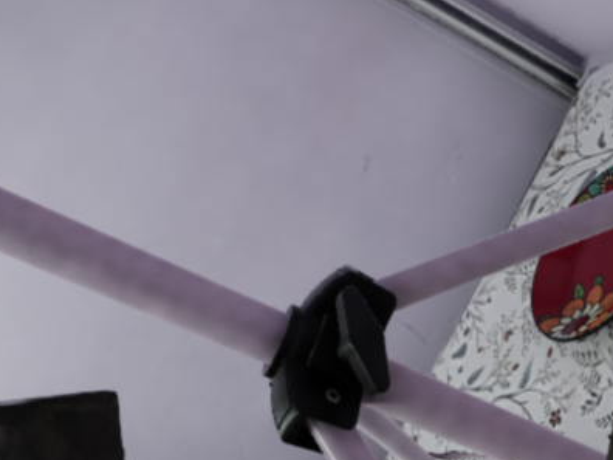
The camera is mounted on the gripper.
**Tell me how far into the scene the music stand at (341, 347) sits, measured from the camera.**
Roughly 183 millimeters.

**Give me the range from the camera to the spot at (288, 316).**
Roughly 205 millimeters.

**Order the spot at (240, 369) and the spot at (530, 279) by distance to the camera: which is closest?**
The spot at (530, 279).

**Can you tell if the spot at (284, 171) is closer to the camera than the spot at (420, 417)?**
No.

